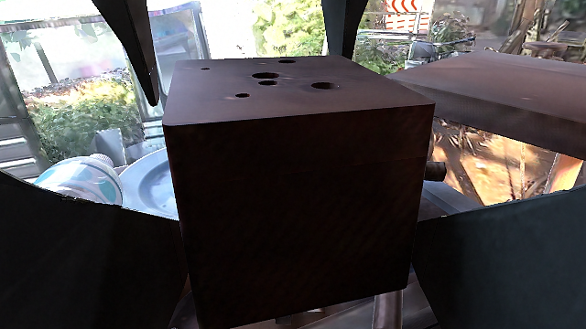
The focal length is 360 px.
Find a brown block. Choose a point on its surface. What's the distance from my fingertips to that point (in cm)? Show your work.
Where the fingertips would meet: at (300, 217), depth ≈ 10.8 cm
Brown block: at (261, 176), depth ≈ 8.2 cm
Ahead = object depth − fingertip depth = 8.2 − 10.8 = -2.6 cm
Right of the fingertips ≈ -0.9 cm
Down from the fingertips ≈ -1.3 cm
Straight-line distance = √(ahead² + right² + down²) = √((-2.6)² + (-0.9)² + (-1.3)²) = 3.0 cm
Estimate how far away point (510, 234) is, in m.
0.063
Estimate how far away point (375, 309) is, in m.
0.220
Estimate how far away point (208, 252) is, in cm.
8.7
